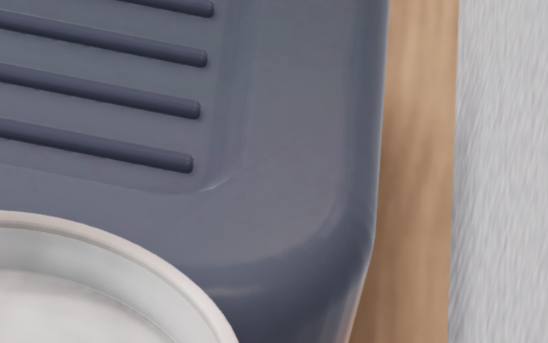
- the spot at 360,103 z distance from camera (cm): 63.7
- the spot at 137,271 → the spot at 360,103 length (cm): 10.7
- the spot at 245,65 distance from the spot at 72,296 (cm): 10.7
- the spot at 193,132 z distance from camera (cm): 62.6
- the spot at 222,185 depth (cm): 60.8
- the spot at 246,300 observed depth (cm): 58.9
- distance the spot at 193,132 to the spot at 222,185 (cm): 2.0
